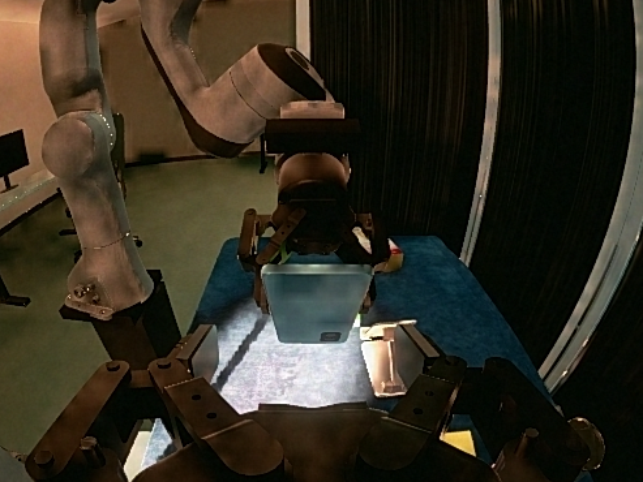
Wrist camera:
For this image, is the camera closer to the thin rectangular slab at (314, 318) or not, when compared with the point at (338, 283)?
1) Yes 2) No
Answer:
2
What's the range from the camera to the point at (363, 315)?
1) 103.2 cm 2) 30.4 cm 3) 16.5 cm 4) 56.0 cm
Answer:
4
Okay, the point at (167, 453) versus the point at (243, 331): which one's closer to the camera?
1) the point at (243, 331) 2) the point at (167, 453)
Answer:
2
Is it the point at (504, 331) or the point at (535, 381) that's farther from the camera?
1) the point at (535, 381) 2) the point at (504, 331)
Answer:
2
